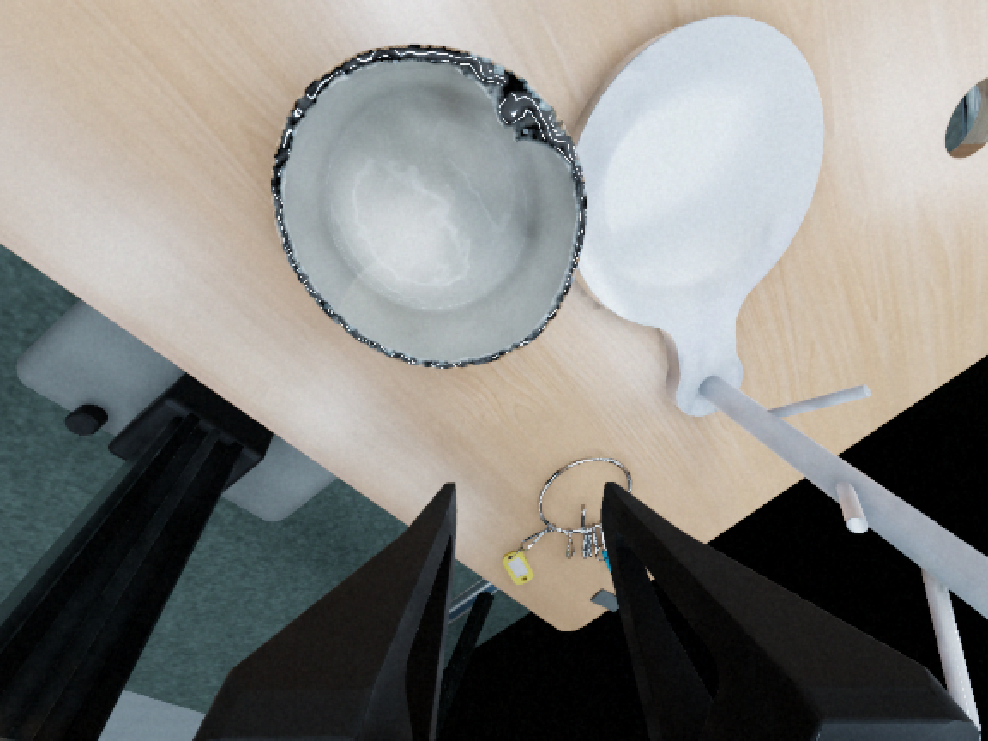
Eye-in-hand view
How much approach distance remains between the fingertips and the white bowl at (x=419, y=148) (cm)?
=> approximately 14.3 cm
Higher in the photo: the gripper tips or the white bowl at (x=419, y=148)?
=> the white bowl at (x=419, y=148)
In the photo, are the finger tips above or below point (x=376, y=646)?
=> above
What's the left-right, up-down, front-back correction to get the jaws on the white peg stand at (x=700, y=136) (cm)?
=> right by 10.8 cm, up by 11.0 cm, forward by 17.4 cm
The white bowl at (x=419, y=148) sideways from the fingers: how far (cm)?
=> left by 4.9 cm
